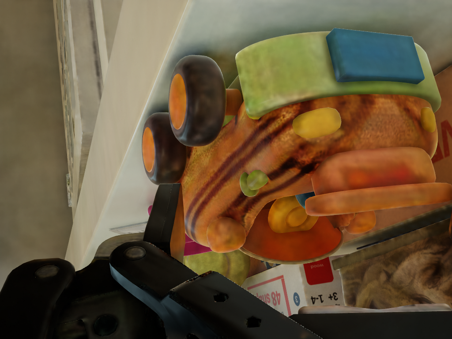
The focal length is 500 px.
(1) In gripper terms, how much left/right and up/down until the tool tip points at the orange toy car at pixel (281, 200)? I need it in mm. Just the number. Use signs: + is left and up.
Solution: 8, -11
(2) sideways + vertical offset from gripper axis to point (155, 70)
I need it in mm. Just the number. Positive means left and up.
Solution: 54, 36
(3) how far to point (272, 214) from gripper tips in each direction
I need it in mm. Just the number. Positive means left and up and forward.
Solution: 11, -16, 14
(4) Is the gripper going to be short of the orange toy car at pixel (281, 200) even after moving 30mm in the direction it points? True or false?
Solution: false
